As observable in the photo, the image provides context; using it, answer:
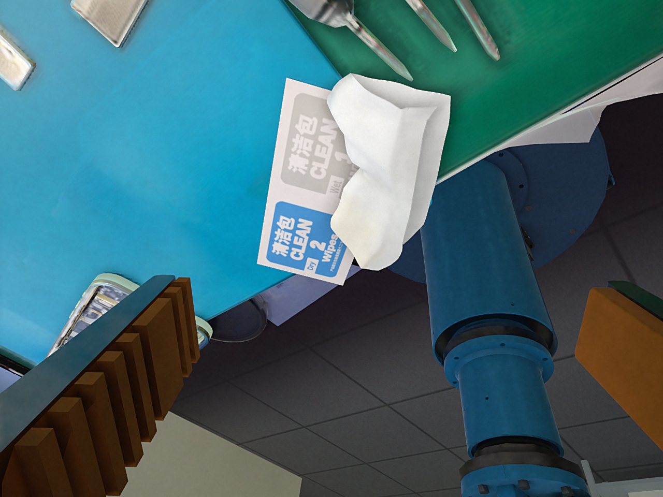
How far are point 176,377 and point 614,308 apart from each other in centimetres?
6.9

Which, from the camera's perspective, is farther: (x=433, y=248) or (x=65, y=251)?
(x=433, y=248)

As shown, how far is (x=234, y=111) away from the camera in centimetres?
14.6

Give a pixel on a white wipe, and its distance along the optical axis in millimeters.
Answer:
(409, 136), 132 millimeters

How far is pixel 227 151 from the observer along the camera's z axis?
0.517ft

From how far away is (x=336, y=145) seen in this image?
14.8 centimetres

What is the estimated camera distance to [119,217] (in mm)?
189

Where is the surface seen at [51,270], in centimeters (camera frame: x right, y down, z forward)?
(-15.9, 1.3, 22.4)

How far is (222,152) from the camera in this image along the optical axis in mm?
158

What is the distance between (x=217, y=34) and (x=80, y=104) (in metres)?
0.065

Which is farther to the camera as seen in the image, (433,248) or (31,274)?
(433,248)

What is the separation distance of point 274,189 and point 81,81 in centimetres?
8.0

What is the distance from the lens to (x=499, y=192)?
2.258ft

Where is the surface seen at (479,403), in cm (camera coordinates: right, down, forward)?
(17.2, 17.9, 45.6)

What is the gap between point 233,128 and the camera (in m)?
0.150

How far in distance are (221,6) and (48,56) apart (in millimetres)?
69

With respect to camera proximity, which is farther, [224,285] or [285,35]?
[224,285]

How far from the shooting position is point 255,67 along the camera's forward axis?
134 mm
